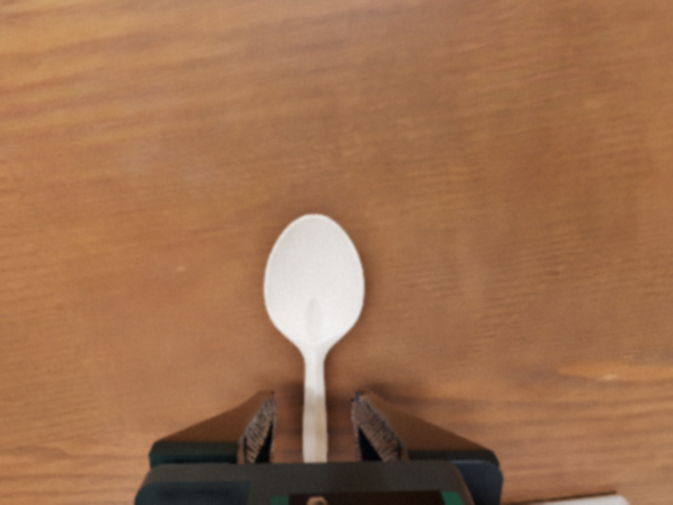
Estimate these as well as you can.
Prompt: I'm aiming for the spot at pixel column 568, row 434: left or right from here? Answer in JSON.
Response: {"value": "right"}

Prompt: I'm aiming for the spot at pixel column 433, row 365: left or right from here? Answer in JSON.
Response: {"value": "right"}

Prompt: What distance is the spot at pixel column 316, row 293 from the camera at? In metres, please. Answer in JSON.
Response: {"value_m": 0.177}

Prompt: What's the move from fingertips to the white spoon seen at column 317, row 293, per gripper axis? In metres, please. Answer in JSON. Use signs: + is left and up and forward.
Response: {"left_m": -0.001, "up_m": 0.044, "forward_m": 0.007}

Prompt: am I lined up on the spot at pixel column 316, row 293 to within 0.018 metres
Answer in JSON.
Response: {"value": false}

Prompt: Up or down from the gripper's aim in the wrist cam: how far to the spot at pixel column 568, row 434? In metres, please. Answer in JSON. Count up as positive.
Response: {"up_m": -0.036}

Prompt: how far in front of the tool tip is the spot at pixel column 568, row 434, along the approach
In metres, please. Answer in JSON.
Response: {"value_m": 0.030}

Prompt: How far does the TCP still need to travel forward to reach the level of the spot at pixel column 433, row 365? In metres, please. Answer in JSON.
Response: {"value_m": 0.020}

